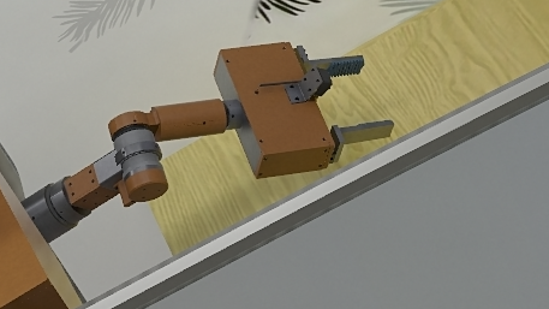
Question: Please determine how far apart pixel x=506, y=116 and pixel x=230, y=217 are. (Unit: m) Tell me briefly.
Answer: As the crow flies, pixel x=506, y=116 to pixel x=230, y=217 is 1.2 m.

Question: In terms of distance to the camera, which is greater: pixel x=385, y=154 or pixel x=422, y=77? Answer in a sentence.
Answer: As for pixel x=385, y=154 and pixel x=422, y=77, the farther away is pixel x=422, y=77.

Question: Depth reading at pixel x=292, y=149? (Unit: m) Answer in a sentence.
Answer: From where the picture was taken, pixel x=292, y=149 is about 2.4 m away.

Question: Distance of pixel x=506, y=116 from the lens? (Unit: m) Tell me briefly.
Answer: Pixel x=506, y=116 has a depth from the camera of 1.5 m.

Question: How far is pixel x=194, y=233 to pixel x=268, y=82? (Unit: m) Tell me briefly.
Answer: Going straight from pixel x=194, y=233 to pixel x=268, y=82 covers 0.3 m.

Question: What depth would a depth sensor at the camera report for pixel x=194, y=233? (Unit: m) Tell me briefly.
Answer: By my estimate, pixel x=194, y=233 is 2.7 m from the camera.

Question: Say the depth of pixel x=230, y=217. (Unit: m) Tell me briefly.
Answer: Along the camera's viewing axis, pixel x=230, y=217 is 2.7 m out.

